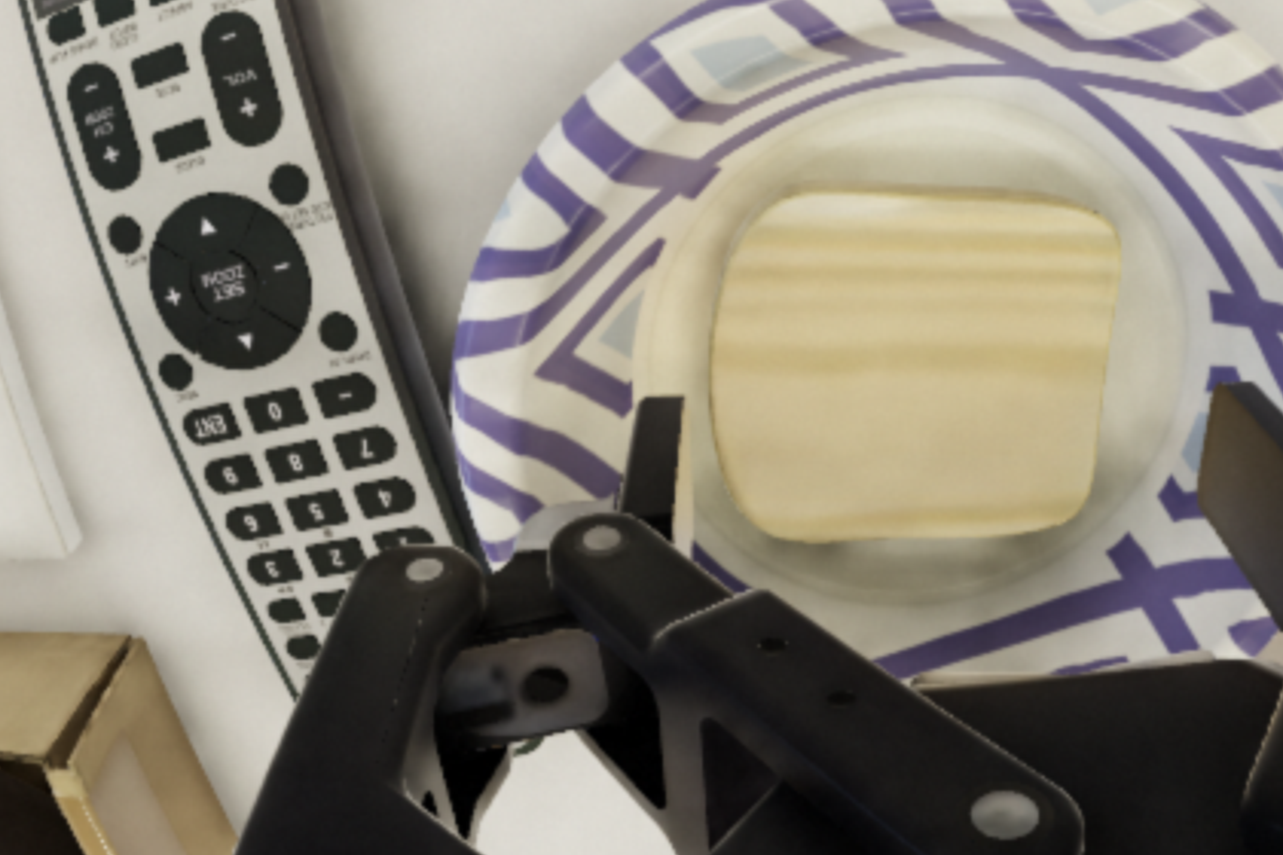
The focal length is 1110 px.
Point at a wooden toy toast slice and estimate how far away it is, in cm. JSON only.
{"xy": [862, 331], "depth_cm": 18.5}
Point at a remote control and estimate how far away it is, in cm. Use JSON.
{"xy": [184, 74], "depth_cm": 15.1}
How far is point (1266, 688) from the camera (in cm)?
9.4
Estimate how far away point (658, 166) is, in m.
0.154
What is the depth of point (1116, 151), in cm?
18.0
